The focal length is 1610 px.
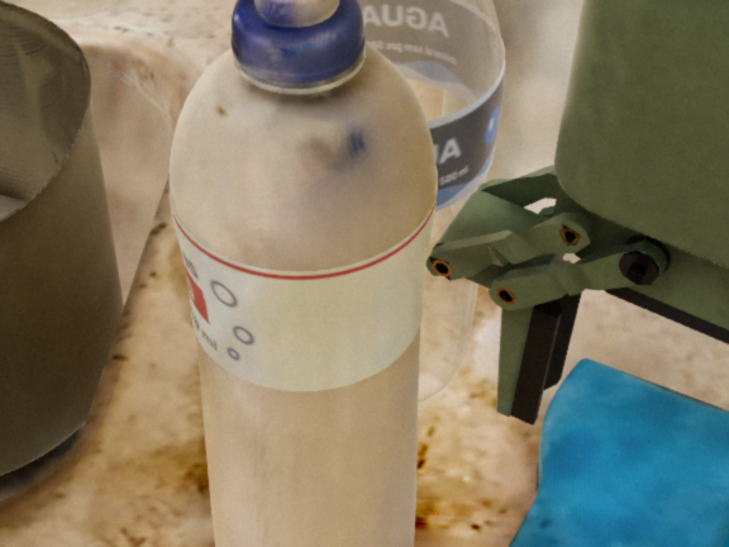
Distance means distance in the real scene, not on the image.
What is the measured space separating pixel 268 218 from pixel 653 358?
0.872ft

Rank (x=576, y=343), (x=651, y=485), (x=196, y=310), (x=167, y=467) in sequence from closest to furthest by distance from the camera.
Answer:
(x=196, y=310) < (x=651, y=485) < (x=167, y=467) < (x=576, y=343)

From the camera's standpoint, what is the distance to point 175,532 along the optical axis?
0.537 m

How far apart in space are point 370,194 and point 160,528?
0.693 ft

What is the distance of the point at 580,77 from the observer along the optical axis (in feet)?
1.232

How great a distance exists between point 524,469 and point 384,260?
19.7cm

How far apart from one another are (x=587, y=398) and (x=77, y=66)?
0.268m

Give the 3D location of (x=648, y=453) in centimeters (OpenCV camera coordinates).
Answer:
(9.3, 5.9, 52.7)

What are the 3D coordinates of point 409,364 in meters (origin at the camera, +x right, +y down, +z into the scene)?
(0.012, 0.024, 0.424)

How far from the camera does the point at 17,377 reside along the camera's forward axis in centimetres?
64.5

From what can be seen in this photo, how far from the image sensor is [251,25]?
1.167 ft

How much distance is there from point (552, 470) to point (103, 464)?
15.6 cm

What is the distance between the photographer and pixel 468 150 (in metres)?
0.491

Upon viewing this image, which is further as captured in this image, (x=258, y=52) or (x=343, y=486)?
(x=343, y=486)

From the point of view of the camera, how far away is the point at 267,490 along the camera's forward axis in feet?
1.432

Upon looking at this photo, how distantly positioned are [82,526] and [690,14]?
29.1 cm

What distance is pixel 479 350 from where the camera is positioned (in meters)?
0.597

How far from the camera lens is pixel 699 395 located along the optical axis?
58.1cm

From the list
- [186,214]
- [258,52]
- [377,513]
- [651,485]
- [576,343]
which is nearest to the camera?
[258,52]

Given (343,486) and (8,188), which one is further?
(8,188)

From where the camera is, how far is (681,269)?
40.7 cm

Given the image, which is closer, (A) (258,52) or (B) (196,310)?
(A) (258,52)

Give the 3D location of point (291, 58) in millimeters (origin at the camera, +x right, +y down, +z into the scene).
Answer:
(-16, -47, 353)
